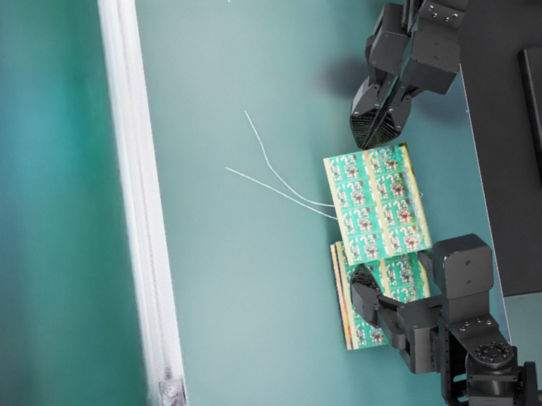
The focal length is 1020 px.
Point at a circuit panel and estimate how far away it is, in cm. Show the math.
Pixel: (375, 227)
Edges: (365, 150), (391, 256)
Size in pixels = √((391 - 365)² + (256 - 150)²) = 109 px
Actual size ≈ 12.2 cm
Distance = focal length · actual size / size in pixels = 1020 · 12.2 / 109 = 114.2 cm
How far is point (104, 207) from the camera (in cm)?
116.0
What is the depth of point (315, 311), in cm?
117.3
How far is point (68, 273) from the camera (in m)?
1.14
